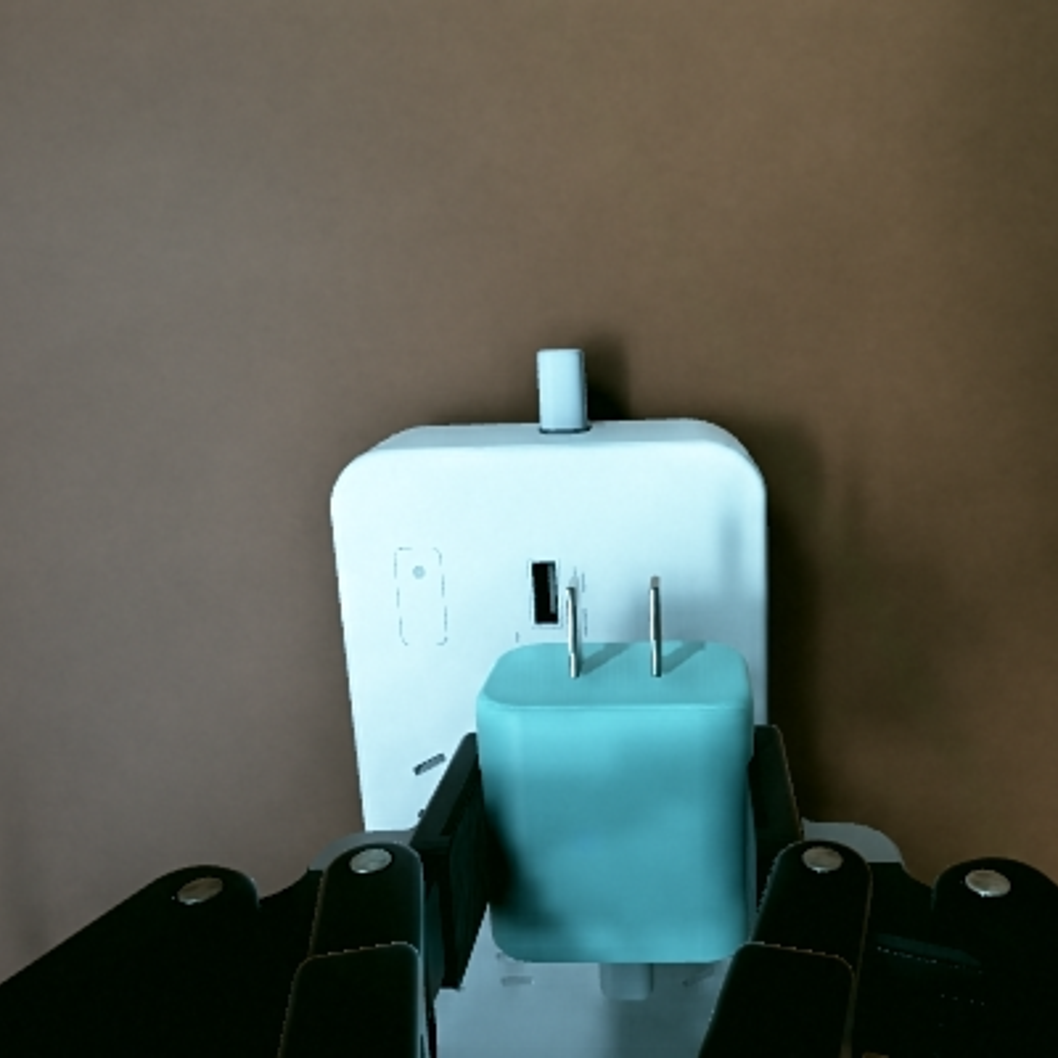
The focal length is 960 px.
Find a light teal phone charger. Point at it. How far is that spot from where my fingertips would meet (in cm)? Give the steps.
Where the fingertips would meet: pixel (624, 777), depth ≈ 16.5 cm
Light teal phone charger: pixel (659, 741), depth ≈ 13.8 cm
Ahead = object depth − fingertip depth = 13.8 − 16.5 = -2.7 cm
Right of the fingertips ≈ 0.6 cm
Down from the fingertips ≈ -1.2 cm
Total distance = √(ahead² + right² + down²) = √((-2.7)² + 0.6² + (-1.2)²) = 3.0 cm
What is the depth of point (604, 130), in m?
0.20
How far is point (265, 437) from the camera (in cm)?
21.3
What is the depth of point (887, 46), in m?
0.20
